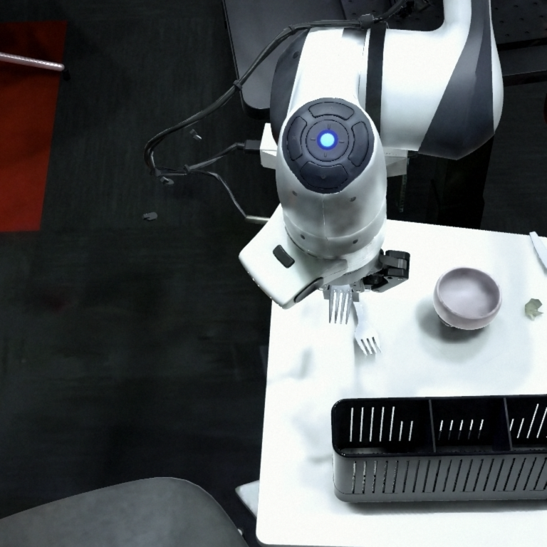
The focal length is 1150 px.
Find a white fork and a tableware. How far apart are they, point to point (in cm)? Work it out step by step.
White fork: pixel (338, 290), depth ≈ 117.2 cm
Tableware: pixel (469, 295), depth ≈ 128.6 cm
Difference across the image ≈ 15.3 cm
Depth difference = 128.6 - 117.2 = 11.4 cm
Distance = sqrt(difference across the image^2 + depth difference^2) = sqrt(15.3^2 + 11.4^2) = 19.1 cm
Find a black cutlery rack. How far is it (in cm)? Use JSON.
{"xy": [419, 471], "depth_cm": 109.9}
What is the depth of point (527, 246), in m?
1.349
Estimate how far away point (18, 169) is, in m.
2.342
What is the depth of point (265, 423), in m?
1.218
